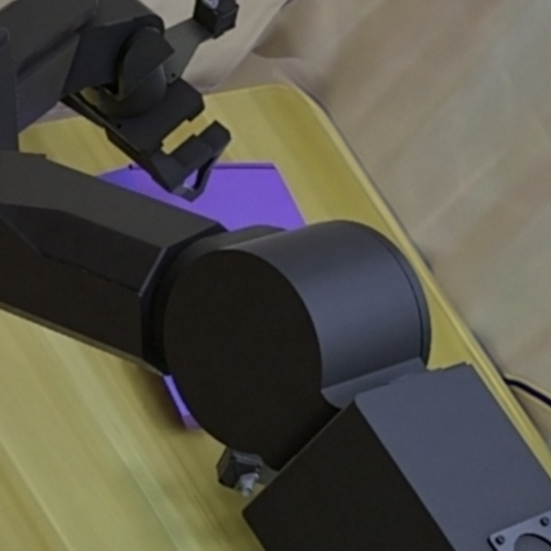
In camera coordinates, point <216, 187> has a depth of 8 ft.
The distance from the camera to point <490, 372> is 9 ft.
distance from point <324, 543> to point <490, 372> is roughly 3 ft
The nearer to the camera, of point <457, 382> and point <142, 87>, is point <457, 382>.
The scene depth at point <324, 543> is 6 ft.
The distance between the lens and point <120, 256> is 6 ft.
The camera sees point <207, 138> at a depth of 8 ft.
